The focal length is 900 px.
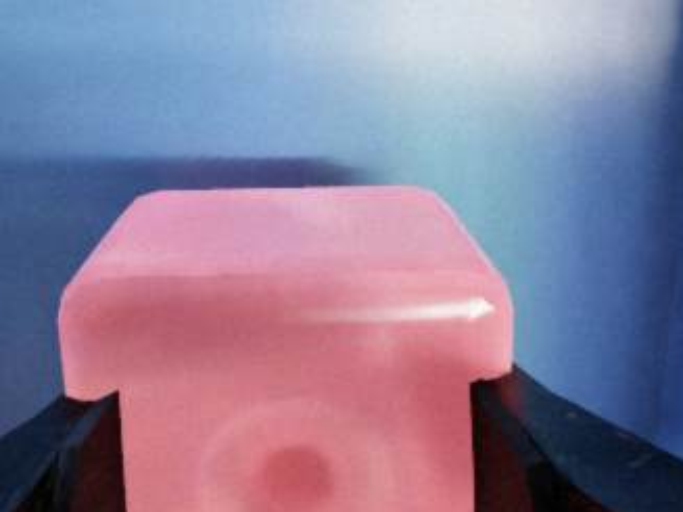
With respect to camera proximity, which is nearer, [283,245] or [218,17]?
[283,245]

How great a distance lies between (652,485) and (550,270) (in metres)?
0.109

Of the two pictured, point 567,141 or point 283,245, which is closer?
point 283,245

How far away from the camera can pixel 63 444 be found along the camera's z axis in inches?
3.78

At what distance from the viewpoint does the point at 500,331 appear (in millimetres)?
114

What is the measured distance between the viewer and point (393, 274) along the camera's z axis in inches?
4.41

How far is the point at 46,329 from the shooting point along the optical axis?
0.183m

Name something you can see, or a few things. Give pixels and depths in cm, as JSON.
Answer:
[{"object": "pink cube", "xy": [310, 431], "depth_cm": 11.6}]

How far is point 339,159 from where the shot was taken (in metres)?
0.177

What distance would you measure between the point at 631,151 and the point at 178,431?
112 mm

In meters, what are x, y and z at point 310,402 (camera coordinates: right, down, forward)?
(-0.004, 0.018, 0.114)

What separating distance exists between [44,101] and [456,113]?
7.9cm

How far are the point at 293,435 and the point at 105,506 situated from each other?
2.5 centimetres

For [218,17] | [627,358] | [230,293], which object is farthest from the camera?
[627,358]

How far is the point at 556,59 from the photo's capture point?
0.174 m

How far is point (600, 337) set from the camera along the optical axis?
193mm

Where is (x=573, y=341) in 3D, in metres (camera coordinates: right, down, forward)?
(0.049, 0.018, 0.193)

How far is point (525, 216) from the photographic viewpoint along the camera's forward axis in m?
0.183
